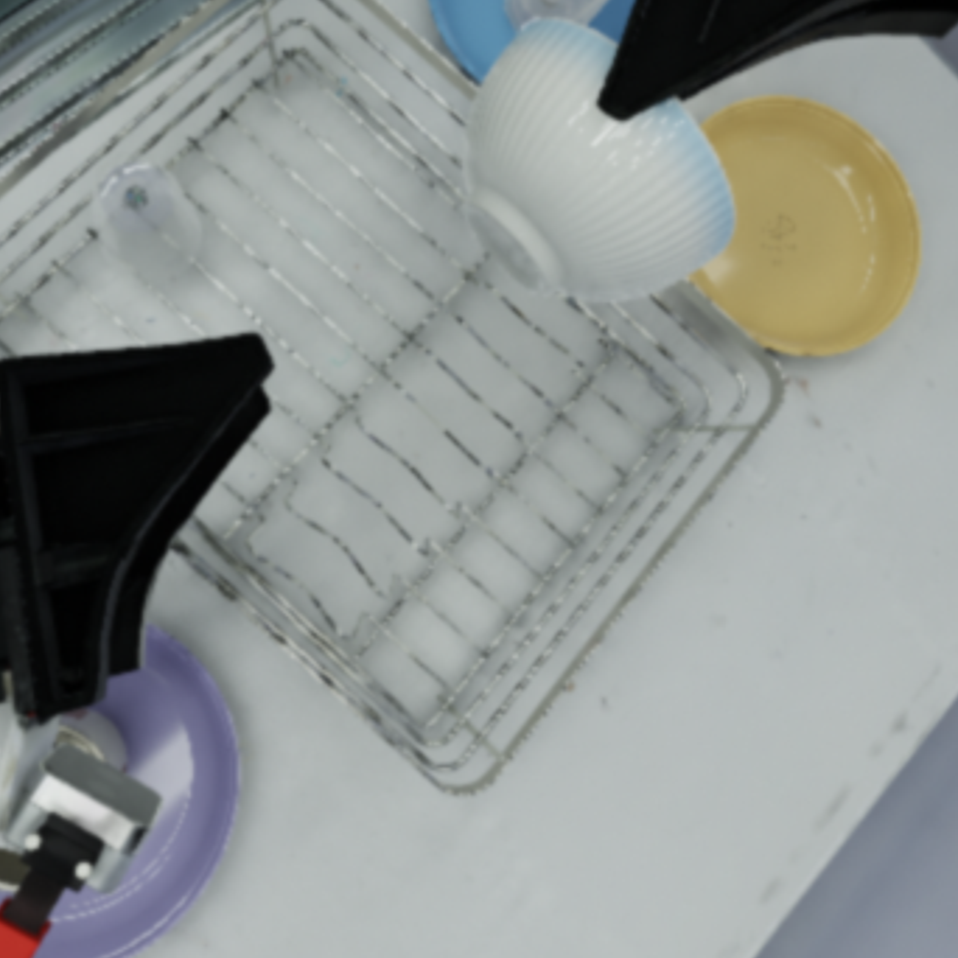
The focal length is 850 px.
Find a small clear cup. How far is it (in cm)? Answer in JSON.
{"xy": [133, 208], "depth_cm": 46.6}
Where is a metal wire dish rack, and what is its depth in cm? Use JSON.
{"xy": [180, 35], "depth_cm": 47.5}
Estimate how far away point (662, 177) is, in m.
0.287
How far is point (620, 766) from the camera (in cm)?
54.6
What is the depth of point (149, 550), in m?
0.330
